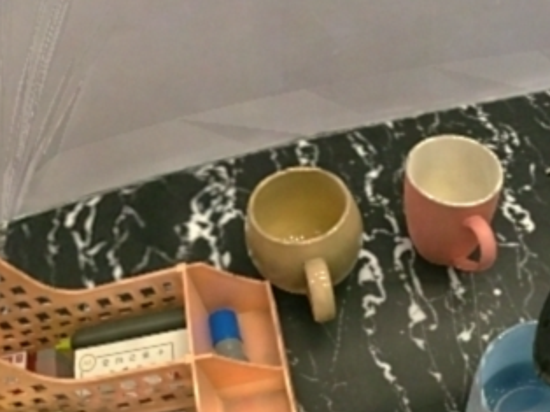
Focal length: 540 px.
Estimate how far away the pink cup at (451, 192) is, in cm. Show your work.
True size ≈ 11.7 cm
Opposite edges: (445, 264), (457, 137)
Size in the image = √((457 - 445)² + (264 - 137)²) = 128 px
Distance = focal length × true size / size in the image = 540 × 11.7 / 128 = 49.4 cm
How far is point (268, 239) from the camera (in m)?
0.43
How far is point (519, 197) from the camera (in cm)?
55.2
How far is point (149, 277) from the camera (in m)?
0.41
